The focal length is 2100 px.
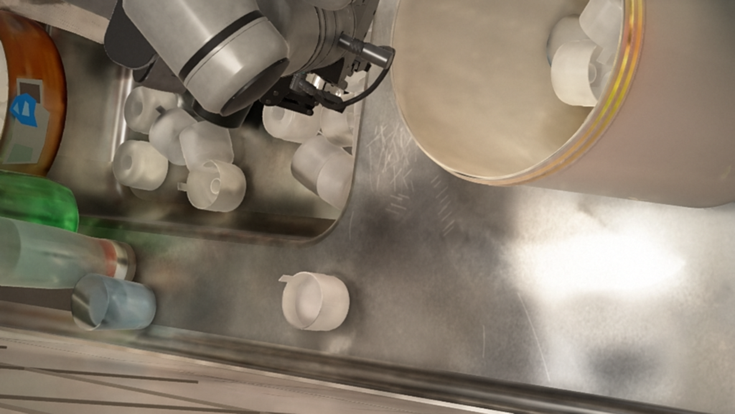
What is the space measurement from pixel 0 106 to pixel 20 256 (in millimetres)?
237

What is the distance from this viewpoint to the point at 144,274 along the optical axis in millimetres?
2173

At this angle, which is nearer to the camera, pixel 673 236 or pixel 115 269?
pixel 673 236

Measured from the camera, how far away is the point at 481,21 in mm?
1660

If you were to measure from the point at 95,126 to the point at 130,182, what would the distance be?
0.328ft

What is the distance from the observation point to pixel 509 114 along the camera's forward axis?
1.678 meters

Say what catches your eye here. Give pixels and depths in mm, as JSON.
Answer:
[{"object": "white cap", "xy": [211, 194], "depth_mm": 2273}, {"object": "blue plastic cup", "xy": [120, 296], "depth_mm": 2114}]

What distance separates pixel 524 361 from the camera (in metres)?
1.817

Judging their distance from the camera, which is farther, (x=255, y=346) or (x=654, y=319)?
(x=255, y=346)

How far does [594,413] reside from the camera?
1751 millimetres

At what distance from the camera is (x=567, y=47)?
1662mm

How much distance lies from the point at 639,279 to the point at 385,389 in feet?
0.919

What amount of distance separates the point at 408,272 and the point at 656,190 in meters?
0.373

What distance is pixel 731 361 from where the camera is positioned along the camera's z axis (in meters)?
1.673

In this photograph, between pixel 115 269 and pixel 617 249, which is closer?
pixel 617 249

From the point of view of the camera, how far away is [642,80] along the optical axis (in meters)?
1.475

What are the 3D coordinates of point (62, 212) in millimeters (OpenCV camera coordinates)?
(-322, 6, 2222)

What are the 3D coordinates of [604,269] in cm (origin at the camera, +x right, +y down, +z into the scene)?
(19.9, 5.2, 177.0)
